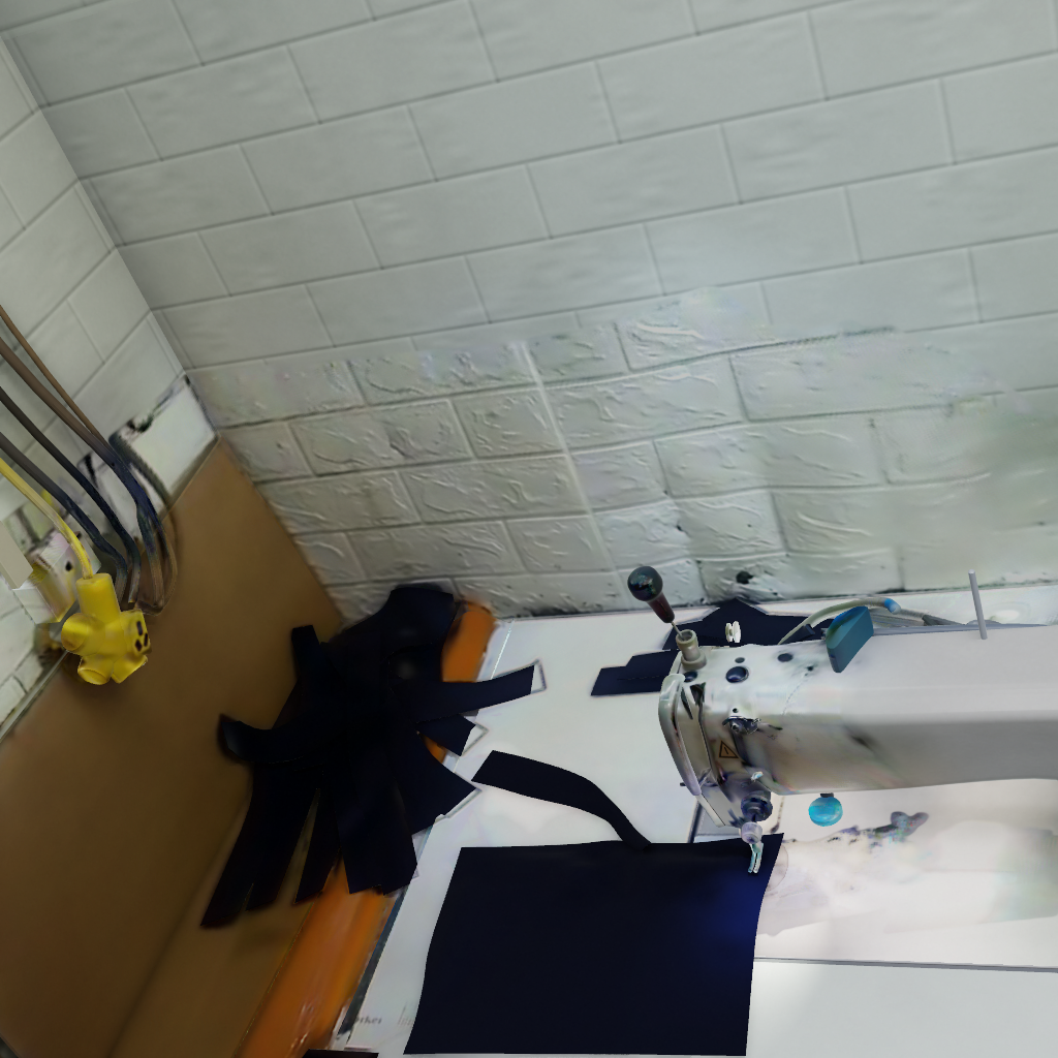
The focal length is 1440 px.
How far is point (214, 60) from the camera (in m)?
1.228
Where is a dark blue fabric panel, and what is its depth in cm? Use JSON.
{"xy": [525, 981], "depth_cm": 115.6}
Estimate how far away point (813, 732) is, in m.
1.008
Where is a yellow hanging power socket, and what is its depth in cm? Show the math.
Position in the image: (103, 635)
Edges: (76, 580), (128, 676)
Size in pixels = sqrt((128 - 76)**2 + (676 - 580)**2) = 109 px
Physical size ~ 9.3 cm
Depth = focal length * physical size / size in pixels = 1440 * 9.3 / 109 = 122.9 cm
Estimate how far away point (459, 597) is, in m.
1.587
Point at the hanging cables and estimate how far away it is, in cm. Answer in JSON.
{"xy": [156, 602], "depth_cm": 134.1}
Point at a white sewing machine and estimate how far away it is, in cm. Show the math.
Position in the image: (829, 696)
Edges: (844, 602), (881, 790)
Size in pixels = sqrt((881 - 844)**2 + (790 - 602)**2) = 192 px
Physical size ~ 14.3 cm
Depth = focal length * physical size / size in pixels = 1440 * 14.3 / 192 = 107.2 cm
